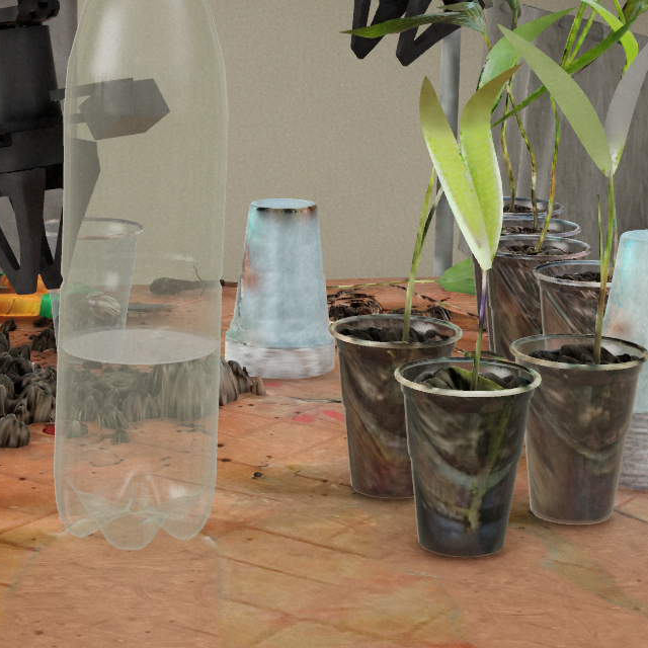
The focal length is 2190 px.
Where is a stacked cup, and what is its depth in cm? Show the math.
Pixel: (276, 265)
Opposite edges: (279, 198), (279, 349)
Apparent size = 349 - 198 = 151 px
Physical size: about 10.1 cm
Distance from the camera = focal length * physical size / apparent size = 2190 * 10.1 / 151 = 146.5 cm
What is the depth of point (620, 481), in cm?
121.3
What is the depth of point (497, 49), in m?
1.150
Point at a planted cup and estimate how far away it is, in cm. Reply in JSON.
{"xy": [472, 514], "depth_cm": 108.7}
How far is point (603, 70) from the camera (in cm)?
202.7
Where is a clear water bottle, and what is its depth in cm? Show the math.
Pixel: (146, 175)
Opposite edges: (60, 271), (220, 276)
Apparent size = sqrt((220 - 60)^2 + (276 - 271)^2) = 160 px
Physical size: about 7.9 cm
Distance from the camera = focal length * physical size / apparent size = 2190 * 7.9 / 160 = 108.1 cm
